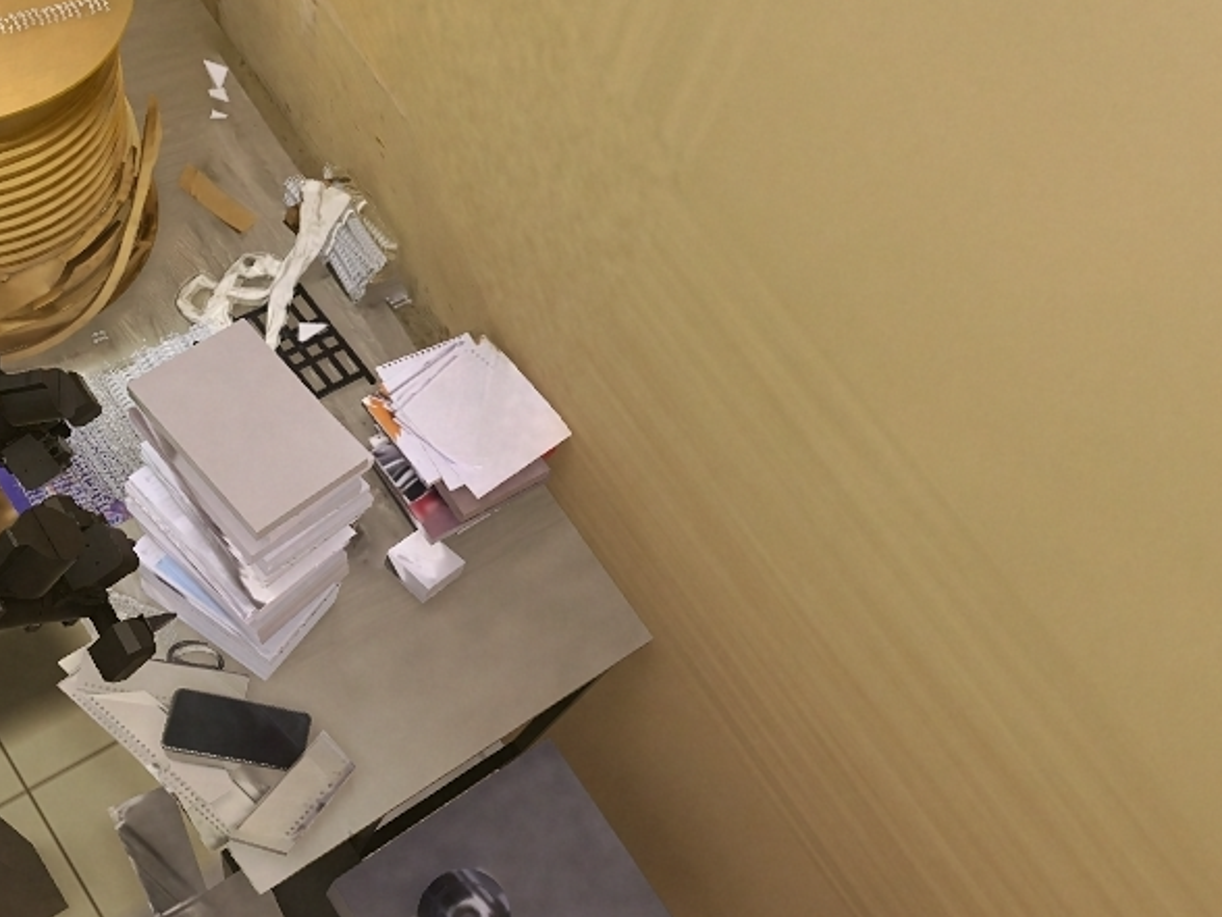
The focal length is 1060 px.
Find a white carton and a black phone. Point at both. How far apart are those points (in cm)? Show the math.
White carton: pixel (412, 564), depth ~ 145.0 cm
Black phone: pixel (213, 730), depth ~ 132.0 cm
Offset across the image ~ 30.7 cm
Depth offset = 145.0 - 132.0 = 13.0 cm
Straight-line distance = sqrt(offset across the image**2 + depth offset**2) = sqrt(30.7**2 + 13.0**2) = 33.3 cm
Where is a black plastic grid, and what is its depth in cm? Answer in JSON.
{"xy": [327, 350], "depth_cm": 159.0}
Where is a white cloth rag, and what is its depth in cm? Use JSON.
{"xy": [308, 240], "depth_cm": 157.9}
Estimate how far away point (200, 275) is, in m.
1.570
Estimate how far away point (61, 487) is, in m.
1.401
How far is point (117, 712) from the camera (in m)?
1.304
